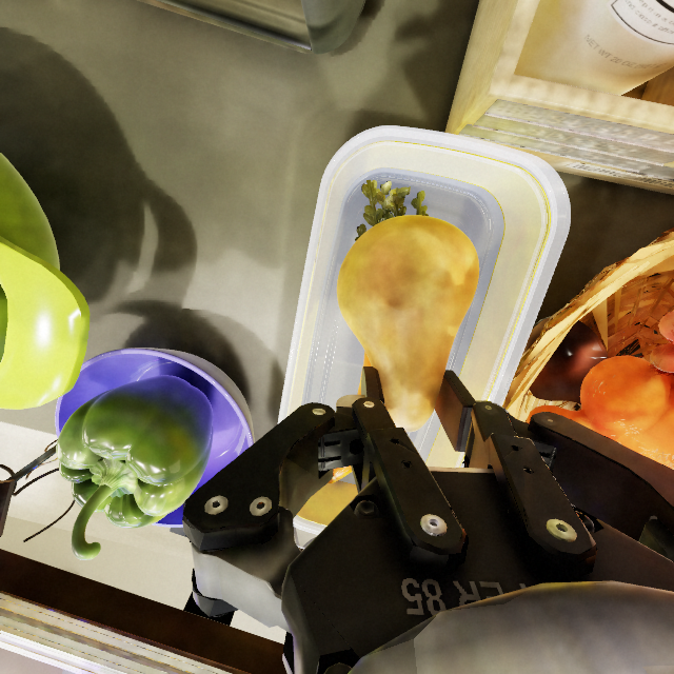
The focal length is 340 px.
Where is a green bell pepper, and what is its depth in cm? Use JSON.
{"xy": [117, 434], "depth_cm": 17.5}
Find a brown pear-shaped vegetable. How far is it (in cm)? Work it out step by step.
Pixel: (408, 330)
Edges: (337, 295), (455, 336)
Span in pixels = √((455 − 337)² + (336 − 295)²) = 125 px
Real span ≈ 5.8 cm
Depth = focal length × real span ÷ span in pixels = 340 × 5.8 ÷ 125 = 15.8 cm
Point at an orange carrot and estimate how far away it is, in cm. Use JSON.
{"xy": [368, 189], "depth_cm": 18.3}
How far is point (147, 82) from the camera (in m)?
0.21
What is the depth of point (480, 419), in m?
0.12
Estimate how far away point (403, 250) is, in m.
0.15
